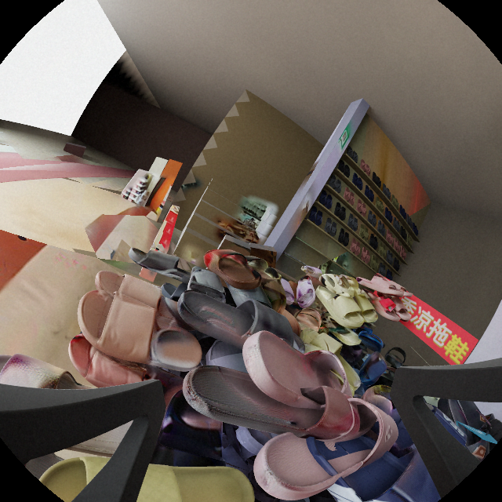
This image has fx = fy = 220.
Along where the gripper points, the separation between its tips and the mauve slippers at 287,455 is 9 cm.
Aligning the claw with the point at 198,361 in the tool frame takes 11 cm to the left and 13 cm down.
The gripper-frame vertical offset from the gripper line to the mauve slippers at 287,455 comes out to 15 cm down.
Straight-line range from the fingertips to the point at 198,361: 33 cm.
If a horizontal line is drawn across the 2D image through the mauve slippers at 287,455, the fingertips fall above it.
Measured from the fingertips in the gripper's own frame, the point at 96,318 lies 25 cm to the left, 4 cm down and 20 cm forward.
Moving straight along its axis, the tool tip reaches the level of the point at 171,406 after 19 cm.
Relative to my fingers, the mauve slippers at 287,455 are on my right.
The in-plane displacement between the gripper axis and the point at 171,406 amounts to 13 cm to the left and 17 cm down.
